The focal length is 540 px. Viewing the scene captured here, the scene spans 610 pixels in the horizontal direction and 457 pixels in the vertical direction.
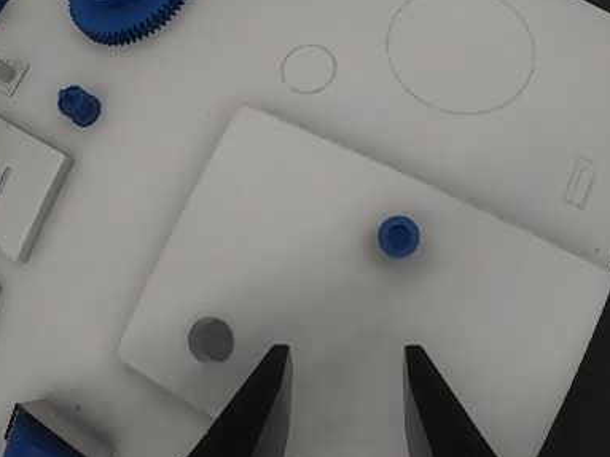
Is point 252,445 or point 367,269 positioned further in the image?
point 367,269

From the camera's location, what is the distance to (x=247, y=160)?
192mm

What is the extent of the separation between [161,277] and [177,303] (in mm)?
11

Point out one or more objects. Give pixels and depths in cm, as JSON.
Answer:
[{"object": "small blue cylinder", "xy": [397, 233], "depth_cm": 16.9}]

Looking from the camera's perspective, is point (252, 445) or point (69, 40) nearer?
point (252, 445)

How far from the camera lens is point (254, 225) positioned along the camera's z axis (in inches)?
7.38

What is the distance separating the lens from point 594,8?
0.642ft

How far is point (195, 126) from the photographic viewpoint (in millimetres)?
213

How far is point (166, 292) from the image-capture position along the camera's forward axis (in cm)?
18.8

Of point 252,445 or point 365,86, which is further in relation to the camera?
point 365,86

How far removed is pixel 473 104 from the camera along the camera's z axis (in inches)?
7.74

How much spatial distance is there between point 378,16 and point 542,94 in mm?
75

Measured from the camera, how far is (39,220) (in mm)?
212

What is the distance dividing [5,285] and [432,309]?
0.182 meters

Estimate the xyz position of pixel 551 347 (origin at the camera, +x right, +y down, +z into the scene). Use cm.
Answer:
(8.2, 4.1, 16.3)

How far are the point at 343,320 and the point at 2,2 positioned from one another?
0.246 metres

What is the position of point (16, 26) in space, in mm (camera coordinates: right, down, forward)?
(-154, -104, 243)

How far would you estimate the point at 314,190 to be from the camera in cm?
18.6
